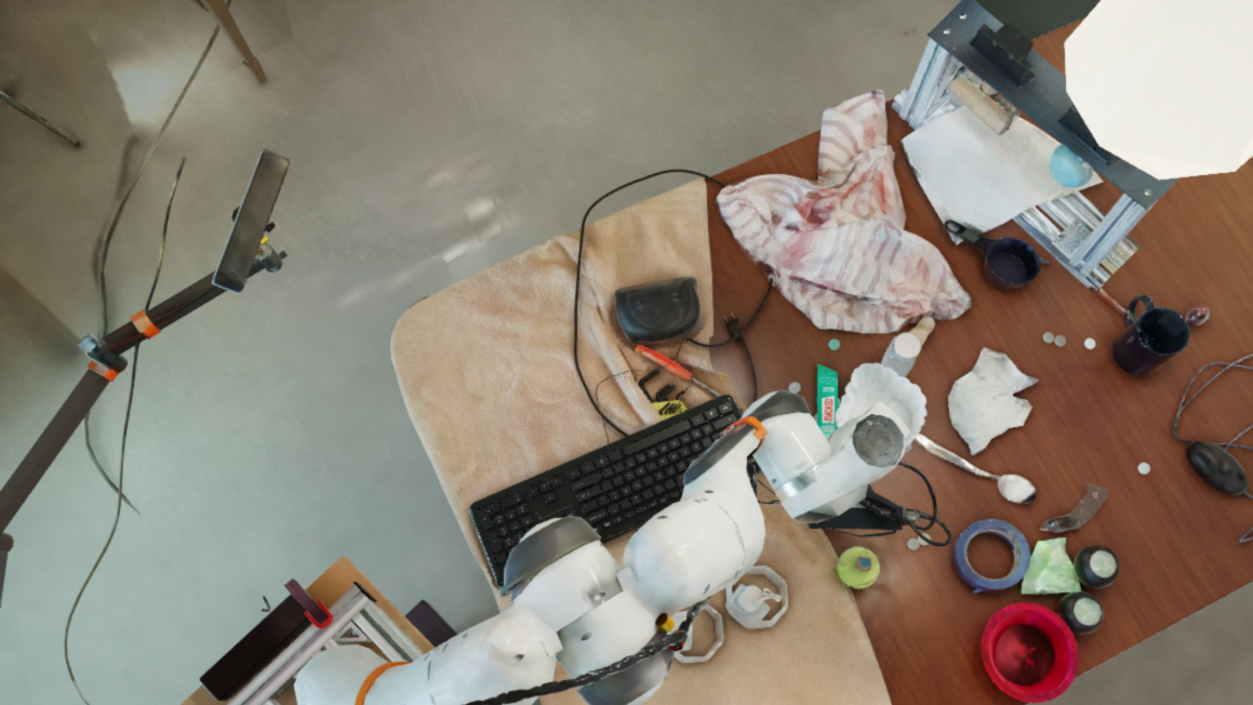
Question: To grasp the blue tape roll seen at (1017, 542), what opening width is needed? Report lengths in m.
Answer: 0.12

Question: Find the distance between the blue tape roll seen at (1017, 542) and the camera. Report lengths in m.
Answer: 1.65

Question: How far off is the silver spoon seen at (1018, 493) from whoever took this picture? Report lengths in m.
Answer: 1.70

